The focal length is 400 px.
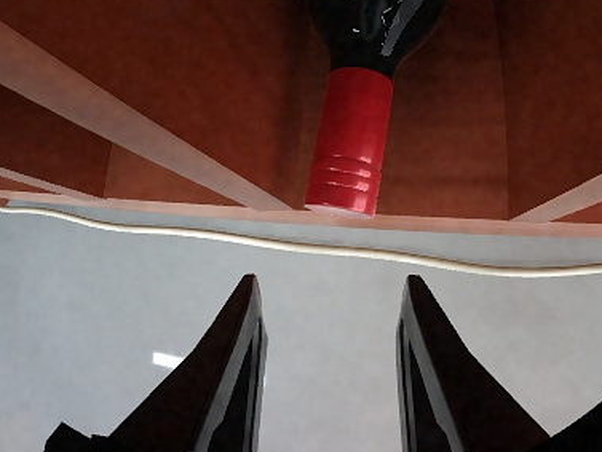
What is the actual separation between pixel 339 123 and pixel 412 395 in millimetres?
94

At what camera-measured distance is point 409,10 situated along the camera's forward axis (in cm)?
13.4

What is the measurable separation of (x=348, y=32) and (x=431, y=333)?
0.12m

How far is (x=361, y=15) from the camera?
13.6 centimetres

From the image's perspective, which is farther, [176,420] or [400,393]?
[400,393]

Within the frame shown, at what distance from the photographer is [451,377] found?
7.3cm

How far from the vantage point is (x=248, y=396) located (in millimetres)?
104

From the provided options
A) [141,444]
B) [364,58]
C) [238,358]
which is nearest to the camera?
[141,444]

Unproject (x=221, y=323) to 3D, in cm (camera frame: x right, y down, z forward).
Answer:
(-1.9, 2.3, 9.3)

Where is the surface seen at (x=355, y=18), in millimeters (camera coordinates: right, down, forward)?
(20, -80, 137)

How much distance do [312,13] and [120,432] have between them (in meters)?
0.16

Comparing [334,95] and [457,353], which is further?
[334,95]

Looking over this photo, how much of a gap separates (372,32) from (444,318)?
108mm

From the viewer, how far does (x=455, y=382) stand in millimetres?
72

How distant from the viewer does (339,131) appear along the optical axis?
0.14 m

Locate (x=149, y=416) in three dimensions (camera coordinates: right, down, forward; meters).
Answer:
(-0.029, 0.036, 0.066)

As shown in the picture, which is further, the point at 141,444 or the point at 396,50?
the point at 396,50

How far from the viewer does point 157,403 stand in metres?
0.07

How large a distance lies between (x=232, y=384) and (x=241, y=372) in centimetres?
2.4

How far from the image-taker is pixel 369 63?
14.0cm

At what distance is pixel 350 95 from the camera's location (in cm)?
14.0

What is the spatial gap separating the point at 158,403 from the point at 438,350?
5.9 cm

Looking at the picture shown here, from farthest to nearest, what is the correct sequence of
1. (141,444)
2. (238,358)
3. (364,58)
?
(364,58)
(238,358)
(141,444)
